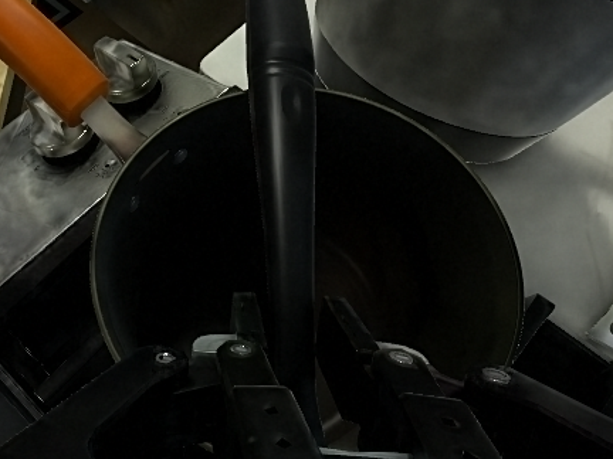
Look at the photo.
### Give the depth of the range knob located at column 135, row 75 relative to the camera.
37.1 cm

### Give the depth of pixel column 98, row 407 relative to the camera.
9.0 cm

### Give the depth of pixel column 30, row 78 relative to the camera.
20.1 cm

